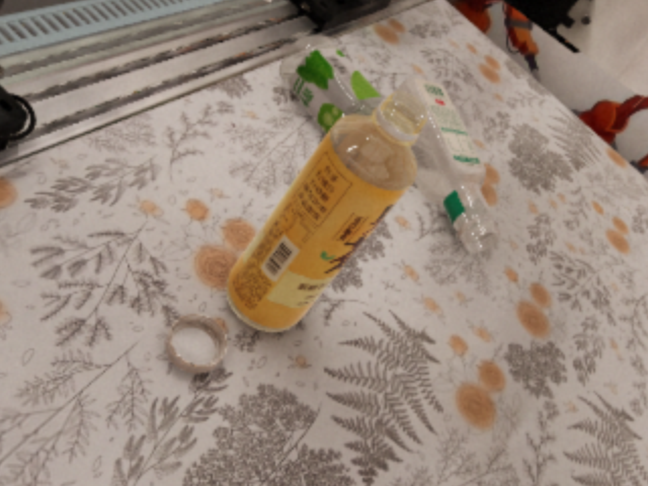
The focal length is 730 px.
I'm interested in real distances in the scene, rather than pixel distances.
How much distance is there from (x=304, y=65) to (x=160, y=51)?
136 mm

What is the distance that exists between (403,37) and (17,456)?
71.6cm

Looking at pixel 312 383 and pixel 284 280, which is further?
pixel 312 383

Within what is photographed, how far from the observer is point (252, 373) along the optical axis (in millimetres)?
523

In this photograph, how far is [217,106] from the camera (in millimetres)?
682

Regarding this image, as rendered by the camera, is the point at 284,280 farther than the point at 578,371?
No

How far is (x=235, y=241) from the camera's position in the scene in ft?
1.937

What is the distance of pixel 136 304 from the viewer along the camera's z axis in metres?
0.514

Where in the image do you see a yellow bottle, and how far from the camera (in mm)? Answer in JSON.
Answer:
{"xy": [306, 239], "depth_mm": 475}

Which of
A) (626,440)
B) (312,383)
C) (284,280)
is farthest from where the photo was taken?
(626,440)

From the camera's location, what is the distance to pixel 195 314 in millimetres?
517

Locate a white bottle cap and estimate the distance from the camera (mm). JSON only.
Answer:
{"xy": [189, 343], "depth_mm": 514}

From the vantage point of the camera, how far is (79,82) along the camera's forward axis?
2.061ft

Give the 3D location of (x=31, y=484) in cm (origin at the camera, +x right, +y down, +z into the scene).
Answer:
(-15.3, 12.6, 41.8)

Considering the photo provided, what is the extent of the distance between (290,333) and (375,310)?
0.089m

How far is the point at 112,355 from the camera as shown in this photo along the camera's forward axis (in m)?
0.484

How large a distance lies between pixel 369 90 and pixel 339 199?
0.993 feet

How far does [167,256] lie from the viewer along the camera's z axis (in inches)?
21.67

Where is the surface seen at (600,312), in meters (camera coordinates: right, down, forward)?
(0.304, 0.077, 0.778)
